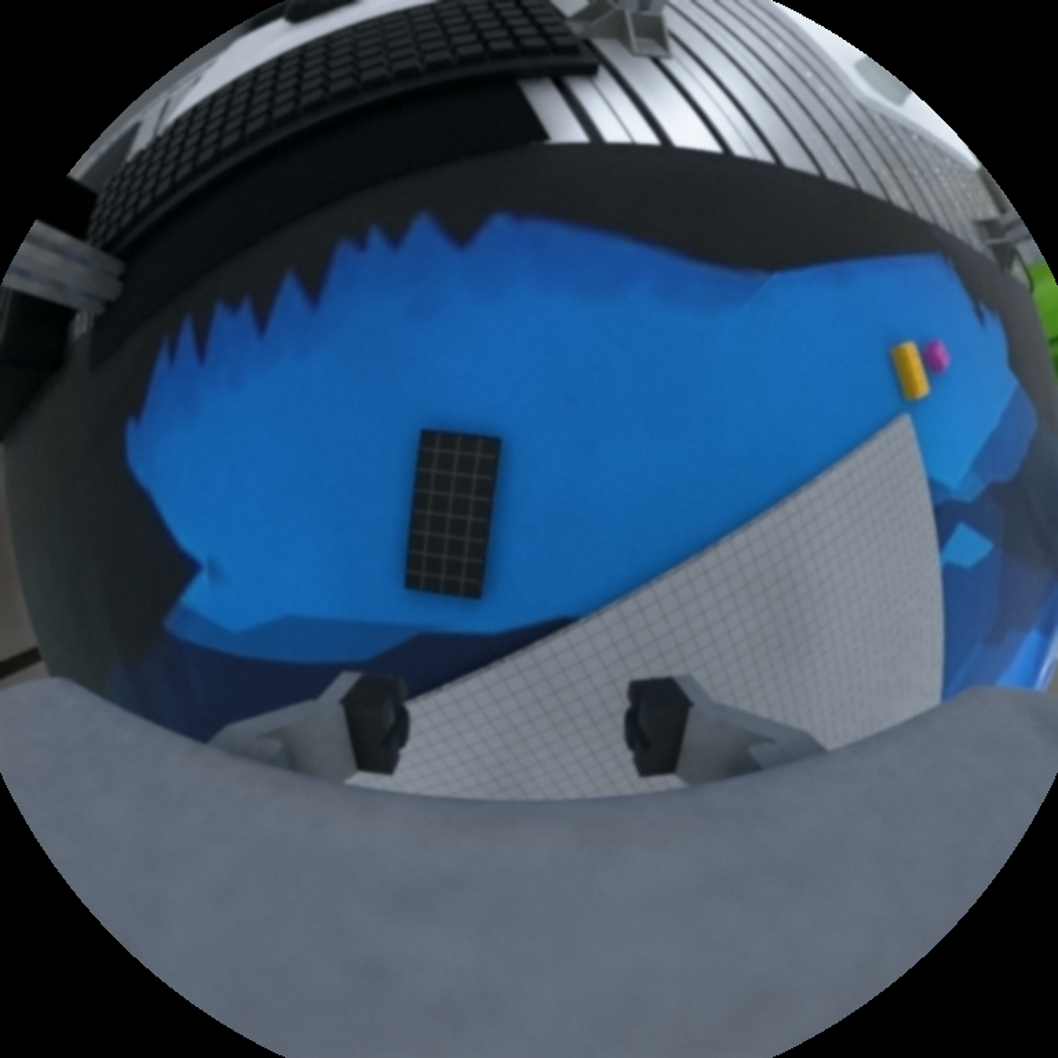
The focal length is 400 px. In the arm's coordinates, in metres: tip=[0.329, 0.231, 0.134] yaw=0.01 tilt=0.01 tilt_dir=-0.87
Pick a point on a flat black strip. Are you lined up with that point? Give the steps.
Flat black strip: pixel (453, 119)
Where the gripper would land: (518, 610)
Gap right in the image ≈ -0.037 m
Gap up in the image ≈ 0.250 m
Image right, in the arm's axes = (cos(yaw), sin(yaw)) = (cos(0.01), sin(0.01)) = (1.000, 0.010)
Image up, in the arm's axes = (-sin(yaw), cos(yaw)) = (-0.010, 1.000)
Move = gap right · image right + gap up · image up = -0.037 · (1.000, 0.010) + 0.250 · (-0.010, 1.000) = (-0.040, 0.250) m
Goal = tip + move = (0.329, 0.231) + (-0.040, 0.250) = (0.289, 0.481) m
Length of the move = √((-0.040)² + 0.250²) = 0.253 m
Lined up (within 0.02 m)? 0.253 ≥ 0.02, so no
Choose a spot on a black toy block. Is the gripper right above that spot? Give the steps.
Black toy block: pixel (456, 500)
Where the gripper would land: (518, 610)
Gap right in the image ≈ -0.024 m
Gap up in the image ≈ 0.045 m
Image right, in the arm's axes = (cos(yaw), sin(yaw)) = (cos(0.01), sin(0.01)) = (1.000, 0.010)
Image up, in the arm's axes = (-sin(yaw), cos(yaw)) = (-0.010, 1.000)
Move = gap right · image right + gap up · image up = -0.024 · (1.000, 0.010) + 0.045 · (-0.010, 1.000) = (-0.024, 0.045) m
Goal = tip + move = (0.329, 0.231) + (-0.024, 0.045) = (0.305, 0.276) m
Length of the move = √((-0.024)² + 0.045²) = 0.051 m
Lined up (within 0.02 m)? 0.051 ≥ 0.02, so no
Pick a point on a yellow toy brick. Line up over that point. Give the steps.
Yellow toy brick: pixel (903, 362)
Where the gripper would land: (518, 610)
Gap right in the image ≈ 0.216 m
Gap up in the image ≈ 0.132 m
Image right, in the arm's axes = (cos(yaw), sin(yaw)) = (cos(0.01), sin(0.01)) = (1.000, 0.010)
Image up, in the arm's axes = (-sin(yaw), cos(yaw)) = (-0.010, 1.000)
Move = gap right · image right + gap up · image up = 0.216 · (1.000, 0.010) + 0.132 · (-0.010, 1.000) = (0.215, 0.134) m
Goal = tip + move = (0.329, 0.231) + (0.215, 0.134) = (0.544, 0.365) m
Length of the move = √(0.215² + 0.134²) = 0.253 m
Lined up already (within 0.02 m)? 0.253 ≥ 0.02, so no
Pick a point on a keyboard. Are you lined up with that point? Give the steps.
Keyboard: pixel (372, 105)
Where the gripper would land: (518, 610)
Gap right in the image ≈ -0.085 m
Gap up in the image ≈ 0.270 m
Image right, in the arm's axes = (cos(yaw), sin(yaw)) = (cos(0.01), sin(0.01)) = (1.000, 0.010)
Image up, in the arm's axes = (-sin(yaw), cos(yaw)) = (-0.010, 1.000)
Move = gap right · image right + gap up · image up = -0.085 · (1.000, 0.010) + 0.270 · (-0.010, 1.000) = (-0.088, 0.269) m
Goal = tip + move = (0.329, 0.231) + (-0.088, 0.269) = (0.241, 0.500) m
Length of the move = √((-0.088)² + 0.269²) = 0.283 m
Lined up (within 0.02 m)? 0.283 ≥ 0.02, so no
